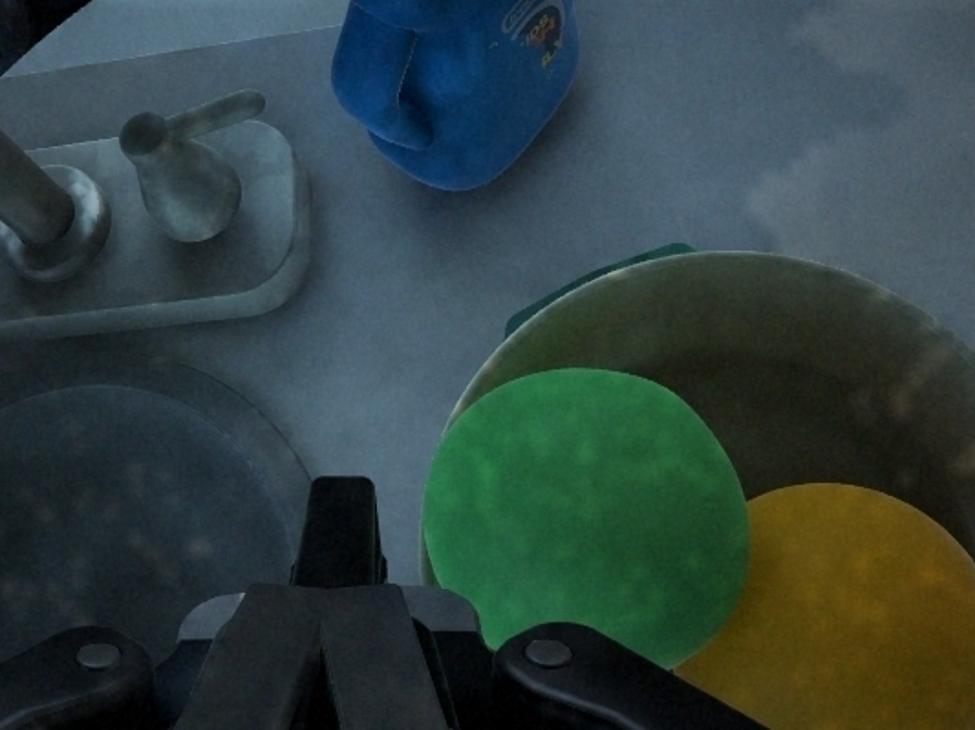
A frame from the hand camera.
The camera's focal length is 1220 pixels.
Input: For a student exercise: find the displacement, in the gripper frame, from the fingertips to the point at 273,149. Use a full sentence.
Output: I'd say 3.0 centimeters to the left, 1.3 centimeters up and 21.4 centimeters forward.
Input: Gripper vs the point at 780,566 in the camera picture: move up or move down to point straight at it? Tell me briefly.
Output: Go down to aim at the point at 780,566.
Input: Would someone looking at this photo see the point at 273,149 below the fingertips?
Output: No.
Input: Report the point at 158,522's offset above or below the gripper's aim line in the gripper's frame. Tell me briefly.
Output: The gripper should go 11.6 centimeters down.
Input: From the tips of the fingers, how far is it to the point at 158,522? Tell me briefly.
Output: Close to 25.3 centimeters.
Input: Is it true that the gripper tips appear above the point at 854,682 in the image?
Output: Yes.
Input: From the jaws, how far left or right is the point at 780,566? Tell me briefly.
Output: 8.2 centimeters to the right or so.
